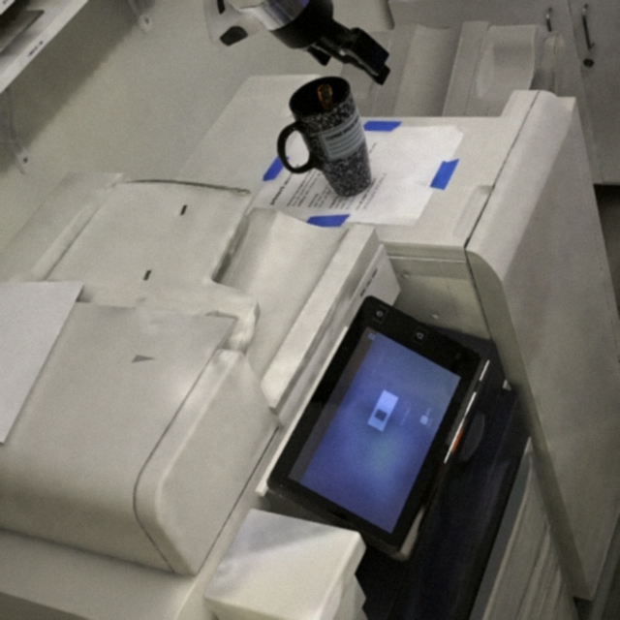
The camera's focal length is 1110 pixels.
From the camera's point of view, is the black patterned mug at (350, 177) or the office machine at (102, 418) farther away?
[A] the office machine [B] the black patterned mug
[B] the black patterned mug

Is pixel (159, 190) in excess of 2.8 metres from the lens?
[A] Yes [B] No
[B] No

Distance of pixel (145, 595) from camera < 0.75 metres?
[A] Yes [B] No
[B] No

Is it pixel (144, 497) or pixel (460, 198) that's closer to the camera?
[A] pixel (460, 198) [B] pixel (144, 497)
[B] pixel (144, 497)

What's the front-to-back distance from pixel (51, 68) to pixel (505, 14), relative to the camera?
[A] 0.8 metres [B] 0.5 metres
[A] 0.8 metres

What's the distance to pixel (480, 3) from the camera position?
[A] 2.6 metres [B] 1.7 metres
[A] 2.6 metres

